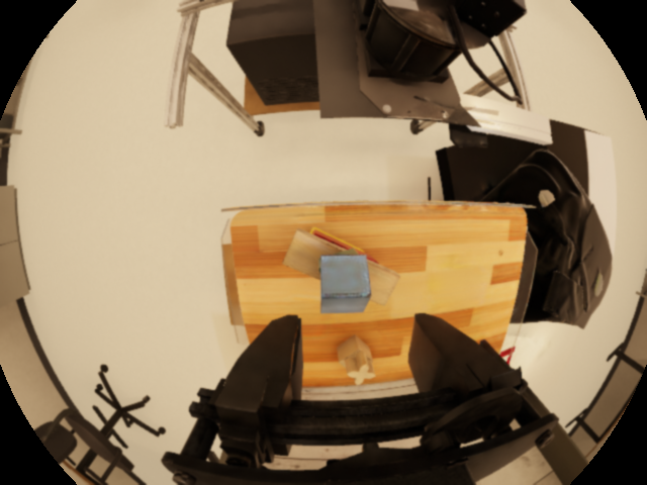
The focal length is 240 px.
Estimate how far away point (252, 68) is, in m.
0.35
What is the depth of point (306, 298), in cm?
26.5
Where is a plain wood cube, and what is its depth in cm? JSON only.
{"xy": [347, 350], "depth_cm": 25.8}
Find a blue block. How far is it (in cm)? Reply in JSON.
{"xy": [350, 285], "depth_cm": 13.5}
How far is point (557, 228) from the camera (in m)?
0.28
